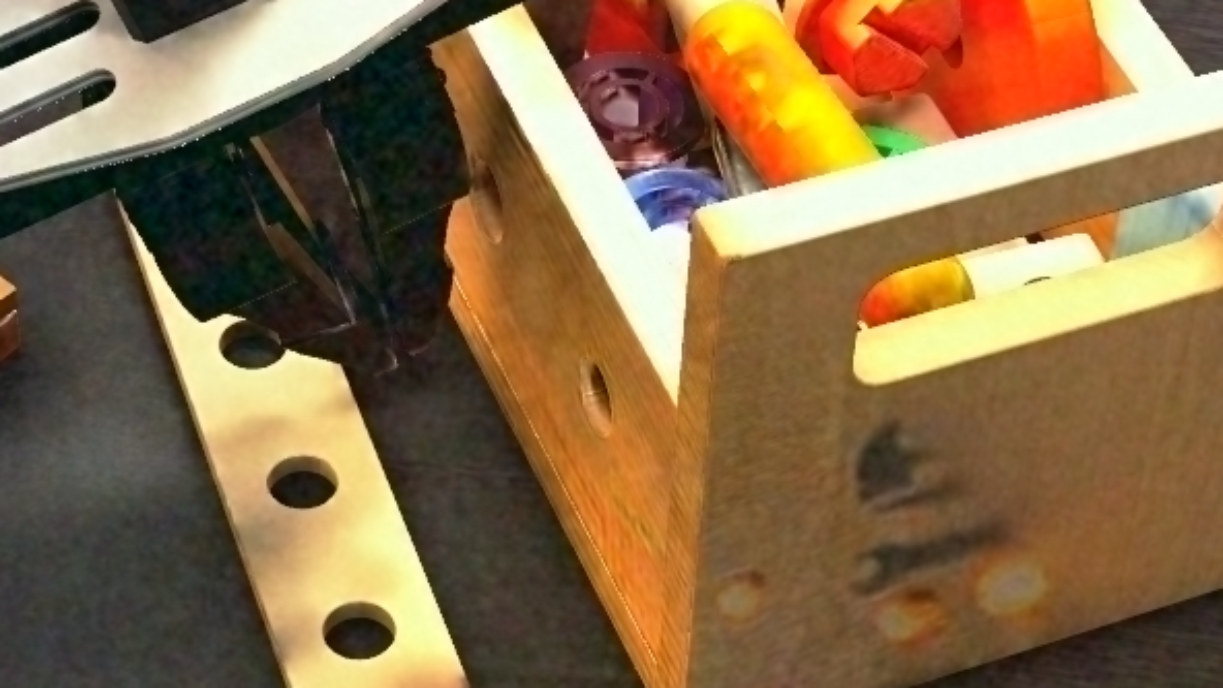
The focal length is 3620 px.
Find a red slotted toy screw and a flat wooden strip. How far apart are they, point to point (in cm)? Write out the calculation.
Red slotted toy screw: pixel (881, 21), depth: about 68.2 cm
Flat wooden strip: pixel (372, 577), depth: about 65.8 cm
Offset in the image plane: about 13.9 cm
Depth offset = 68.2 - 65.8 = 2.4 cm
Distance = sqrt(offset in the image plane^2 + depth offset^2) = sqrt(13.9^2 + 2.4^2) = 14.1 cm
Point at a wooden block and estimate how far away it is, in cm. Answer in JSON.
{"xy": [1, 344], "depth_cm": 69.2}
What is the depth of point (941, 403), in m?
0.599
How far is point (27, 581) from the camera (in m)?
0.659
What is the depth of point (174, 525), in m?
0.671
